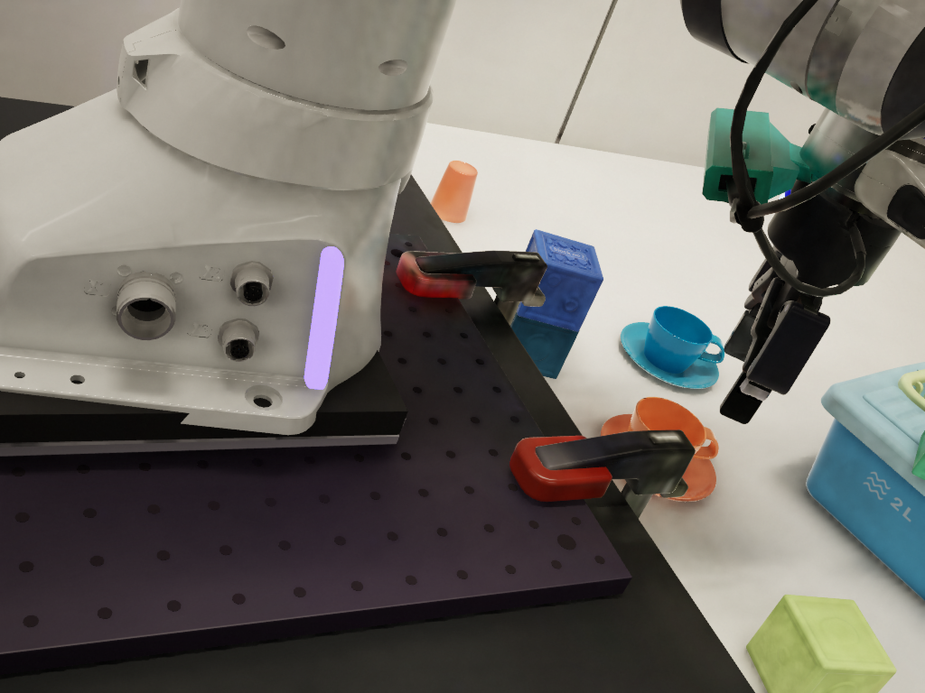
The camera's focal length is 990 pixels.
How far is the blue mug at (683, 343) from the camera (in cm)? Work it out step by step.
Actual span ≈ 7.5 cm
Opposite edges: (646, 331), (724, 357)
Span in the image = √((724 − 646)² + (357 − 331)²) = 82 px
Distance from the camera = focal length × actual span ÷ span in the image = 990 × 7.5 ÷ 82 = 90.5 cm
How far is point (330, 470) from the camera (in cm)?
46.9
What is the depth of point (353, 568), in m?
0.425
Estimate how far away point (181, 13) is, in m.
0.403
